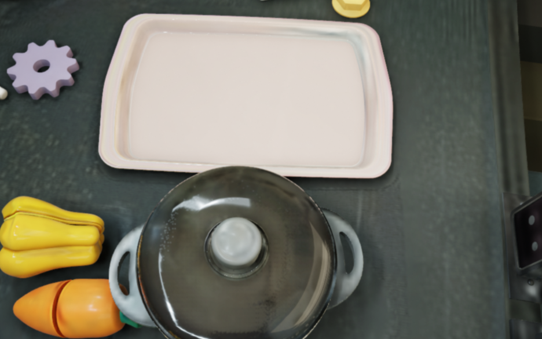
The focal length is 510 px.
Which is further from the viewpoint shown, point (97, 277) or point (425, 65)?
point (425, 65)

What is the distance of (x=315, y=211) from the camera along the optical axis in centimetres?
30.1

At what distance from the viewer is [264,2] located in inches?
18.25

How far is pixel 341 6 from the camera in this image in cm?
45.6

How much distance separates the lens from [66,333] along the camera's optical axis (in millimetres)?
305

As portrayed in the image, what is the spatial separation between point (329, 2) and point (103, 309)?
1.063 feet

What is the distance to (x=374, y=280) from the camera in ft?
1.153

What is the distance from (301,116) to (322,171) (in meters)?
0.055

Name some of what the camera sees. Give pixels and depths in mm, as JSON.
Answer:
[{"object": "shallow pink toy tray", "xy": [208, 99], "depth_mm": 410}, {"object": "yellow toy nut", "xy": [342, 3], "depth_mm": 453}, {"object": "yellow toy vegetable", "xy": [24, 244], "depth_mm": 304}, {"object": "purple toy gear", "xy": [23, 75], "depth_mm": 405}, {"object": "pot lid", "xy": [207, 289], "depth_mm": 274}]

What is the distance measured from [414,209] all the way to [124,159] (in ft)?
0.705

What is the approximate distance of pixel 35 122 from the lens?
39.7 cm

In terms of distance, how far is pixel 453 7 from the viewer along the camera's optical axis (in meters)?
0.470

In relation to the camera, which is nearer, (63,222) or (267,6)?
(63,222)

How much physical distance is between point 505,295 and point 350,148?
0.148 m

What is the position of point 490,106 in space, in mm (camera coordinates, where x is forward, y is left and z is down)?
(419, -179, -51)

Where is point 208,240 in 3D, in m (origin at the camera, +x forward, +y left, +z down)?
(0.284, 0.035, 0.039)

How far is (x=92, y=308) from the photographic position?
0.987 ft

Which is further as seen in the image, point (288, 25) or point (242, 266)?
point (288, 25)
